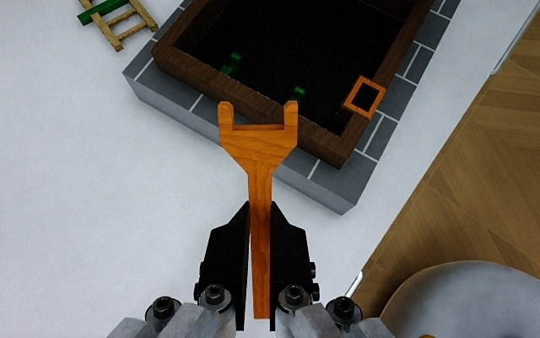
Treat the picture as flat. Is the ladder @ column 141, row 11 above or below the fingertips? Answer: above
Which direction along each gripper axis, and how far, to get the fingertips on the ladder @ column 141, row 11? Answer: 11.1cm left; 8.6cm up; 19.9cm forward
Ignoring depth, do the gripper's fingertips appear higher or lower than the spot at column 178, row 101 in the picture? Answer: lower
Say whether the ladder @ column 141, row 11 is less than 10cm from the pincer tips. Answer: no
